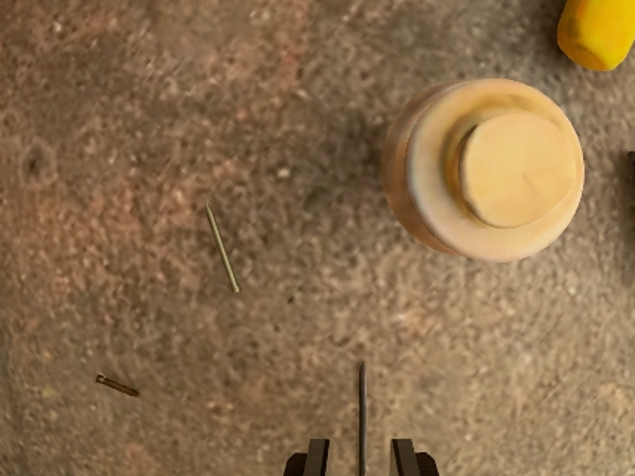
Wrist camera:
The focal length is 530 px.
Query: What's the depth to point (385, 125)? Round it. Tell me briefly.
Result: It's 18 cm away.
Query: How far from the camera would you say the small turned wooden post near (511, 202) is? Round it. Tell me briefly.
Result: The camera is 9 cm from the small turned wooden post near (511, 202).
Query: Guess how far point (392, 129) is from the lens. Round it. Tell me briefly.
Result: 12 cm from the camera.
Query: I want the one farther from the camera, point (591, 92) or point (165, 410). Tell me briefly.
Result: My answer is point (165, 410).
